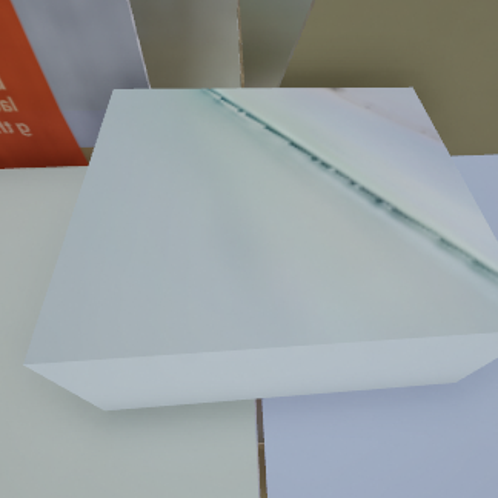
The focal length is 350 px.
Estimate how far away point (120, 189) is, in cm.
7.9
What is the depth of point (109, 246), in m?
0.070
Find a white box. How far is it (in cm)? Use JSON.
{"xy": [203, 277], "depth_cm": 6.7}
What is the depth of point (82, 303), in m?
0.063
